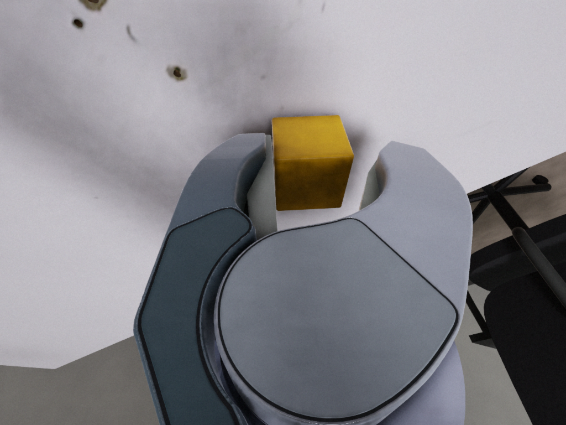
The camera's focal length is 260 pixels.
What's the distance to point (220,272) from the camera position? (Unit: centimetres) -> 6.1 cm
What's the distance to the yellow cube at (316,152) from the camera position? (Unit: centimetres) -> 13.4 cm
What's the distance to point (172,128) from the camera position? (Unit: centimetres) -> 15.8 cm
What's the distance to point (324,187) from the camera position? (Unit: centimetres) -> 14.9 cm
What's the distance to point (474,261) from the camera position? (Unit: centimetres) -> 99.4 cm
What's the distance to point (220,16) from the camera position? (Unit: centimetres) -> 11.7 cm
